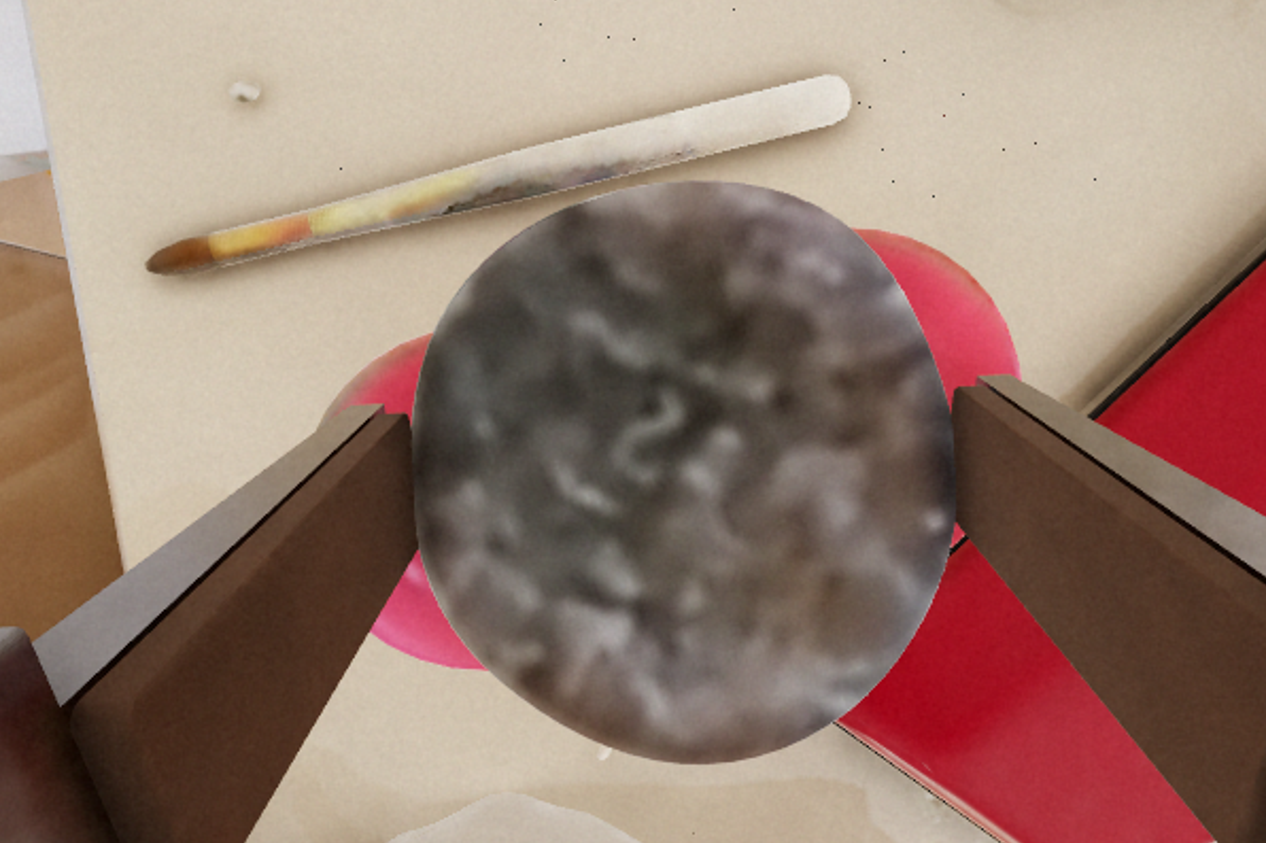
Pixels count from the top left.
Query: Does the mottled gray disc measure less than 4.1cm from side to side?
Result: Nope.
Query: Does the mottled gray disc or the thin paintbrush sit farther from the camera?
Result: The thin paintbrush.
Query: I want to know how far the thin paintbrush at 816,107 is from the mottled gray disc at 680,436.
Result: About 16.0cm.
